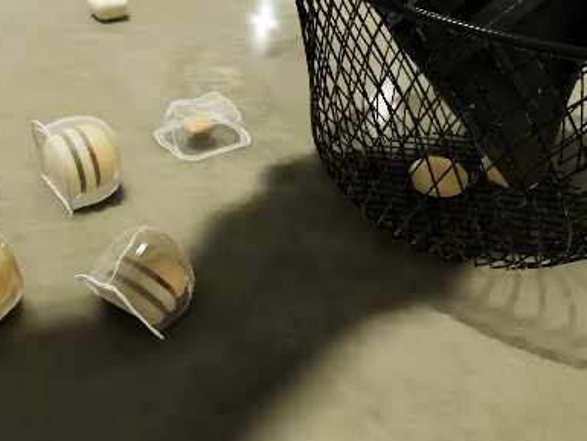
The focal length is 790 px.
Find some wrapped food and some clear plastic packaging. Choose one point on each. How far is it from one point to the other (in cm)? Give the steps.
Wrapped food: pixel (141, 255), depth ≈ 27.2 cm
Clear plastic packaging: pixel (194, 138), depth ≈ 35.9 cm
Difference in the image plane ≈ 5.5 cm
Depth difference = 35.9 - 27.2 = 8.7 cm
Straight-line distance = √(difference in the image plane² + depth difference²) = √(5.5² + 8.7²) = 10.3 cm
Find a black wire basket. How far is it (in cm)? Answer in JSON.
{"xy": [545, 46], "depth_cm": 21.5}
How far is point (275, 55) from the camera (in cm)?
45.6
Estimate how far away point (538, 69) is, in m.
0.291
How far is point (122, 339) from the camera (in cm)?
27.2
